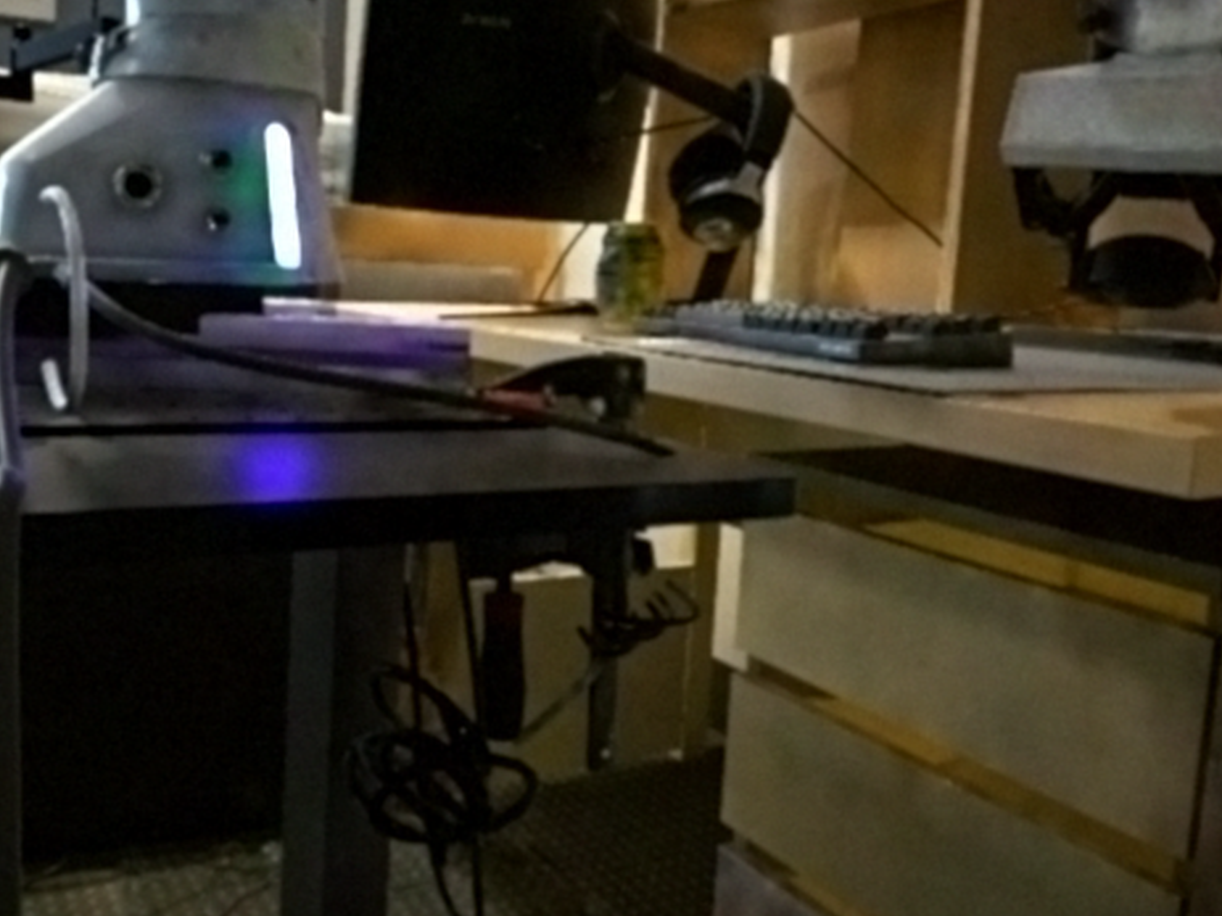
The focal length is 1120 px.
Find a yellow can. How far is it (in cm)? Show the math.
Position in the image: (629, 286)
Opposite edges: (594, 275), (664, 275)
Size in the image = 664 - 594 = 70 px
Real size: about 7.5 cm
Depth = focal length * real size / size in the image = 1120 * 7.5 / 70 = 120.0 cm
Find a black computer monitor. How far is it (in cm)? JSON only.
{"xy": [526, 69], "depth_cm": 133.3}
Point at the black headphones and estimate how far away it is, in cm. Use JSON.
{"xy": [711, 183], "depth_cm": 132.9}
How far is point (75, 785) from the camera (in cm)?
154.5
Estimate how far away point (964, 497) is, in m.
0.88
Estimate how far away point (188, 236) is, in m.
0.59
